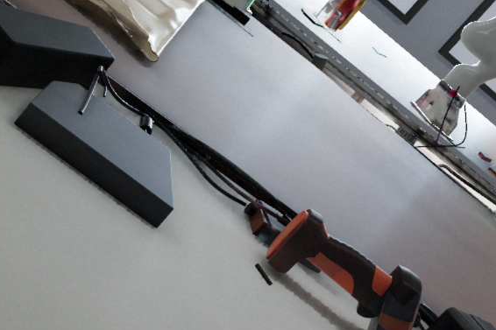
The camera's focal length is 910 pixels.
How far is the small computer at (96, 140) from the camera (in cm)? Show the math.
True span ≈ 16.4 cm
Edge pixels: (36, 96), (173, 196)
Span in pixels = √((173 - 36)² + (196 - 96)²) = 170 px
Depth = focal length · true span / span in pixels = 910 · 16.4 / 170 = 87.8 cm
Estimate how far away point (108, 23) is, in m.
1.32
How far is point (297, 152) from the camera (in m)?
1.50
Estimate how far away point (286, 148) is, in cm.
147.3
